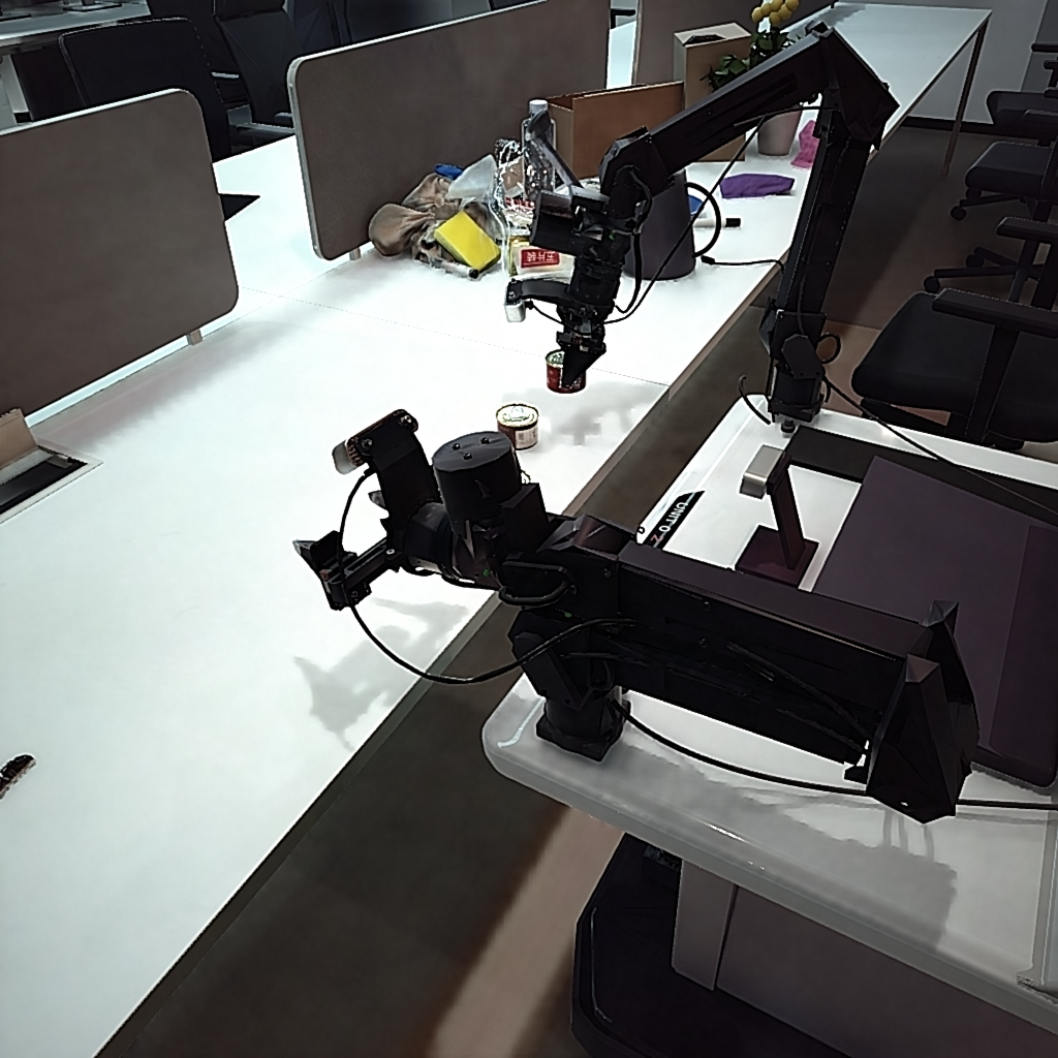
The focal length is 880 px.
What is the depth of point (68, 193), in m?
1.093
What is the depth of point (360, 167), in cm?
155.9
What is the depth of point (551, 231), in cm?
97.6
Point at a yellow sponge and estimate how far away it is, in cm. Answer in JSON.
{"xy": [468, 240], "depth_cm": 155.7}
